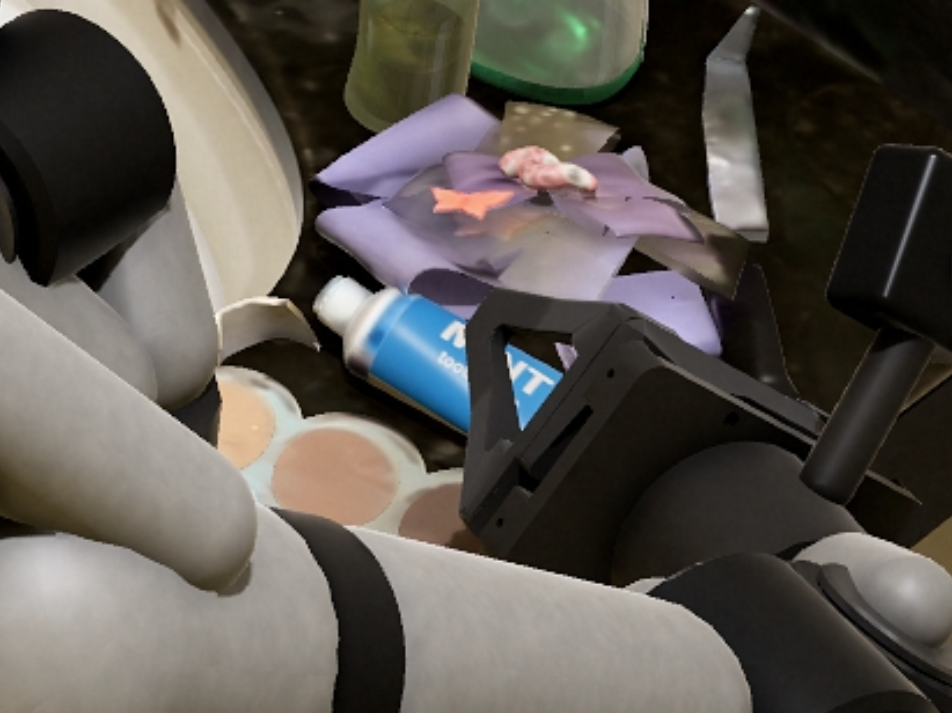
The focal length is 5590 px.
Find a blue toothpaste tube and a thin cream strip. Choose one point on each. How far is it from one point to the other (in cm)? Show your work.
Blue toothpaste tube: at (387, 350), depth: about 153.5 cm
Thin cream strip: at (262, 313), depth: about 155.2 cm
Offset across the image: about 3.6 cm
Depth offset = 155.2 - 153.5 = 1.7 cm
Total distance = sqrt(offset across the image^2 + depth offset^2) = sqrt(3.6^2 + 1.7^2) = 4.0 cm
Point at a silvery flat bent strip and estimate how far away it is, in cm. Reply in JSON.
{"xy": [721, 142], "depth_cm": 162.2}
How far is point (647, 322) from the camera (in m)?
1.342
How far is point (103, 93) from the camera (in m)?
1.291
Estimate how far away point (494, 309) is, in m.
1.409
